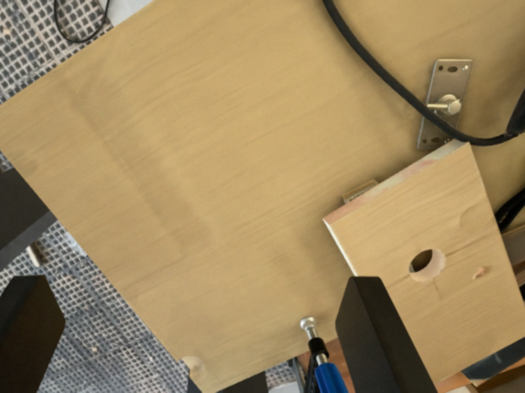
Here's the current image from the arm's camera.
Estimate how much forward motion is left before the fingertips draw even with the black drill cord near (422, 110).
0.214 m
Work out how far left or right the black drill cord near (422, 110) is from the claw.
0.183 m right
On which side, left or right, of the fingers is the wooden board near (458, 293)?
right
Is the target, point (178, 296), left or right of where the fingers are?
left
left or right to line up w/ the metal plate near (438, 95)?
right
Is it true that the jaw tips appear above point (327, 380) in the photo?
yes
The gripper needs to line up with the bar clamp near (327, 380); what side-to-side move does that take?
0.104 m right
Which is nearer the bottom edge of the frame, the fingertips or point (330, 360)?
point (330, 360)
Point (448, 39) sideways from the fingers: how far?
0.206 m right
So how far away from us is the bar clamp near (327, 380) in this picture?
0.304 m
